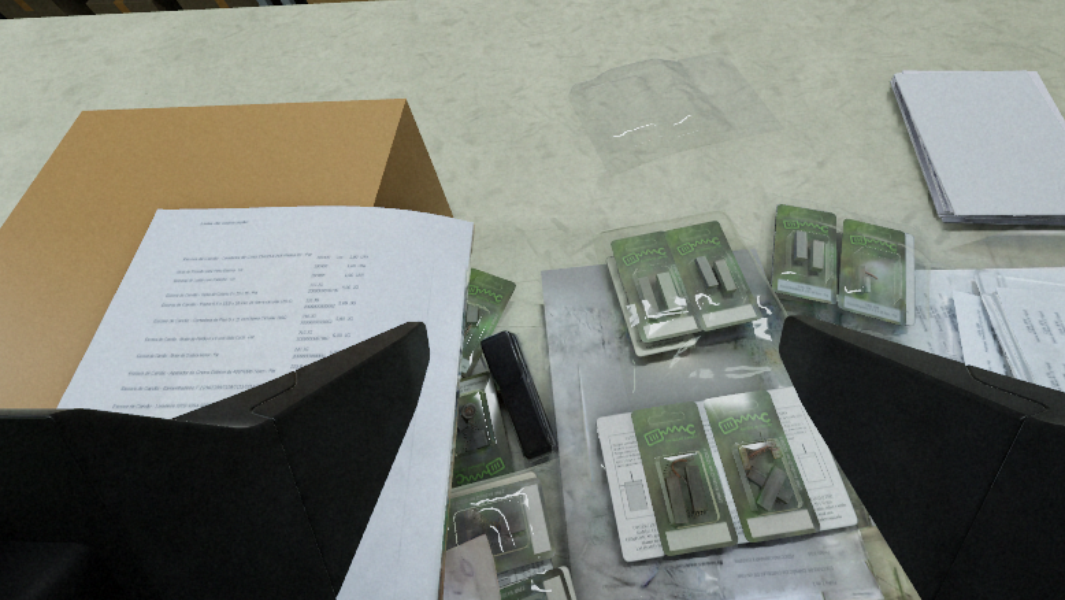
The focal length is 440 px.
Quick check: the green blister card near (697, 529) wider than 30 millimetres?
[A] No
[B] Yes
[B] Yes
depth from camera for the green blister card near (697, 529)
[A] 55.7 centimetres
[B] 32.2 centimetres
[B] 32.2 centimetres
